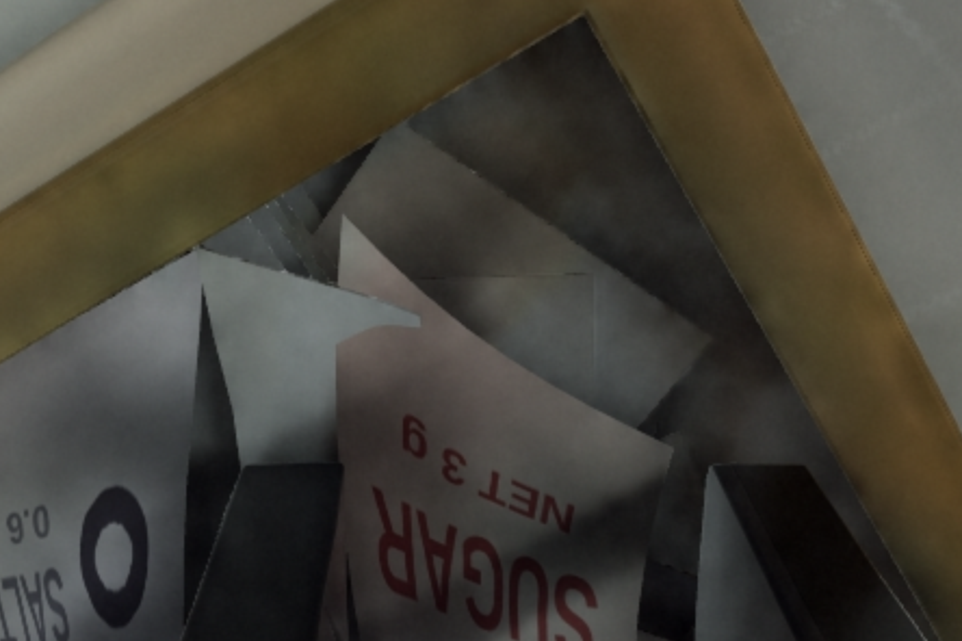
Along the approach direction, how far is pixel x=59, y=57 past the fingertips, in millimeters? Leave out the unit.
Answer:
34
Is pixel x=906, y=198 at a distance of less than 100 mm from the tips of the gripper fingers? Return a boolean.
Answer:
True
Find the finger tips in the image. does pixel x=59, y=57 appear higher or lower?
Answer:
Higher
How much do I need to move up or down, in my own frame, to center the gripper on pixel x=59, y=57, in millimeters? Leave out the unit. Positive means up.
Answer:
+35
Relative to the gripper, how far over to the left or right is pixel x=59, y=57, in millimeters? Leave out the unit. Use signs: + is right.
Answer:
-38
